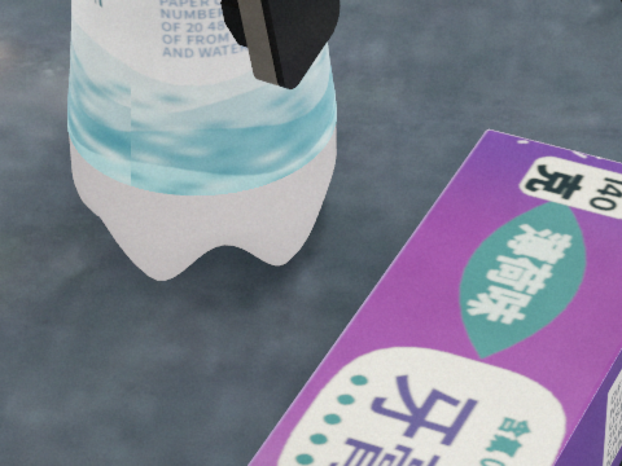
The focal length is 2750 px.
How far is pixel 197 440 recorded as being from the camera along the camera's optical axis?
580mm

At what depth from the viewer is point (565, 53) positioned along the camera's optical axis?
2.277ft

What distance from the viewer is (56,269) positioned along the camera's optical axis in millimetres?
627

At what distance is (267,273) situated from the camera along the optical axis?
24.60 inches

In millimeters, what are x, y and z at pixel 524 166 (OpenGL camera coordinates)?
(46, 14, -595)

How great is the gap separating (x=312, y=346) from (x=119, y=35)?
81 millimetres

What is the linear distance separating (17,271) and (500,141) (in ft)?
0.38

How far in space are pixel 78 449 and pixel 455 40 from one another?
0.577 feet

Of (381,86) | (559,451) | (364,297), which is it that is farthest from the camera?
(381,86)

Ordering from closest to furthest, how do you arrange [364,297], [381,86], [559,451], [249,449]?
1. [559,451]
2. [249,449]
3. [364,297]
4. [381,86]

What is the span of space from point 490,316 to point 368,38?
16.2 centimetres

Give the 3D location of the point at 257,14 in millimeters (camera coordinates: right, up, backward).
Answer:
(-10, 39, -487)

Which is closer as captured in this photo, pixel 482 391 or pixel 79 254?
pixel 482 391

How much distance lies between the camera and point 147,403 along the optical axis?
1.935ft

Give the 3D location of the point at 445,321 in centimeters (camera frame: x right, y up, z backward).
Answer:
(2.7, -1.8, -55.4)

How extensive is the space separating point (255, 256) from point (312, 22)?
13.6cm

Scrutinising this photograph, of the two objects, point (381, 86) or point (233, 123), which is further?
point (381, 86)

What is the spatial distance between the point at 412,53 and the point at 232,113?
0.12m

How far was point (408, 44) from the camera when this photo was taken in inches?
27.48

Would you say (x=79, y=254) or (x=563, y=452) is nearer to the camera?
(x=563, y=452)

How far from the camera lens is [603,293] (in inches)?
22.07

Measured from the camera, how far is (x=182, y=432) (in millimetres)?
582

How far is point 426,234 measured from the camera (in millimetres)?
577
